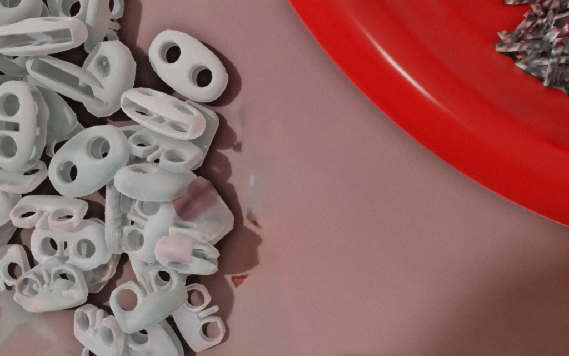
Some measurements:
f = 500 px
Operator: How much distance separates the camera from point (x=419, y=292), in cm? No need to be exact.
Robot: ~14 cm
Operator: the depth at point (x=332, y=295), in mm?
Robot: ~136 mm
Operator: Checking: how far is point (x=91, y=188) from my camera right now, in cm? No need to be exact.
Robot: ~12 cm
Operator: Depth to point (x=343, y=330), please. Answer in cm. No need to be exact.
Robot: ~14 cm
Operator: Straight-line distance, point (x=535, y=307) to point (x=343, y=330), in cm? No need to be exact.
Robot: ~5 cm
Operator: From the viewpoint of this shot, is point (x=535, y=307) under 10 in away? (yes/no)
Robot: yes
